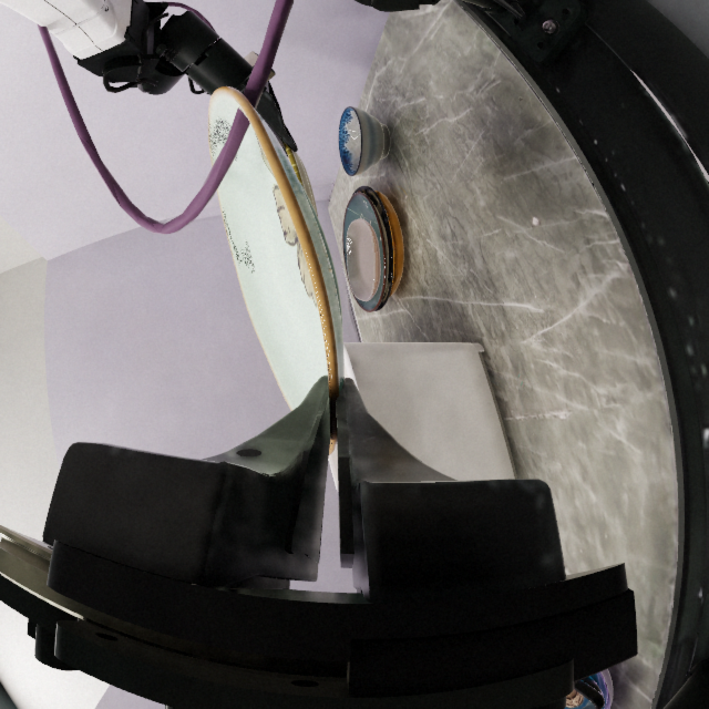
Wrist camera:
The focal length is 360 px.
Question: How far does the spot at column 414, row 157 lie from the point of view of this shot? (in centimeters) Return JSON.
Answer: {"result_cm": 44}

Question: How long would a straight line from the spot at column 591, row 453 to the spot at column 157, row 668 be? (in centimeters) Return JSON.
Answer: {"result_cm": 34}

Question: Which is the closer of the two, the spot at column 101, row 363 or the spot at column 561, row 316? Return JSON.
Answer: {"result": "spot at column 561, row 316"}

